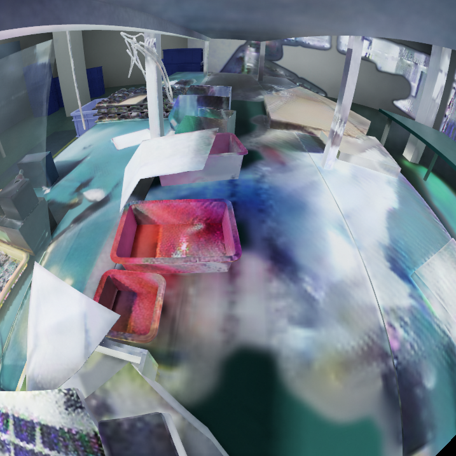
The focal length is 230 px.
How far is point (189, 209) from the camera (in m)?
0.475
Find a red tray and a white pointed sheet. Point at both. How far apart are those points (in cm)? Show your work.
Red tray: pixel (205, 245), depth ≈ 45.1 cm
White pointed sheet: pixel (82, 329), depth ≈ 16.2 cm
Gap across the image ≈ 11.3 cm
Depth gap = 45.1 − 16.2 = 28.9 cm
Straight-line distance = √(gap across the image² + depth gap²) = √(11.3² + 28.9²) = 31.0 cm
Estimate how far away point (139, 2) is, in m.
0.244
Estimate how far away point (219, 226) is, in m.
0.493
